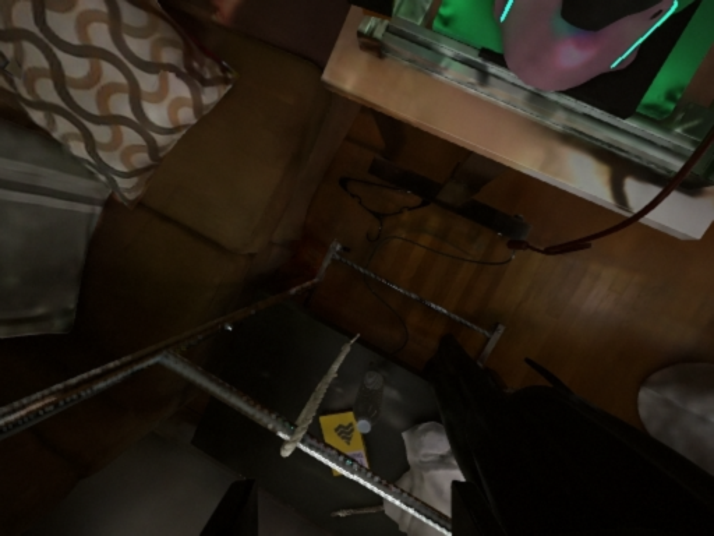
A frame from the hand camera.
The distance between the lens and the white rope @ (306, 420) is 13.9 inches.
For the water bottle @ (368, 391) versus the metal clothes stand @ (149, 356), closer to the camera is the metal clothes stand.
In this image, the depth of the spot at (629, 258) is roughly 41.3 inches.
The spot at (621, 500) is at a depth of 13.3 inches.
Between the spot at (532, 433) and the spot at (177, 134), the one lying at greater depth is the spot at (177, 134).
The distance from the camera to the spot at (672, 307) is 41.0 inches.
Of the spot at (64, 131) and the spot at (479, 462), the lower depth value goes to the spot at (479, 462).
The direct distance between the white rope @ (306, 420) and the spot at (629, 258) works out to 52.1 inches.
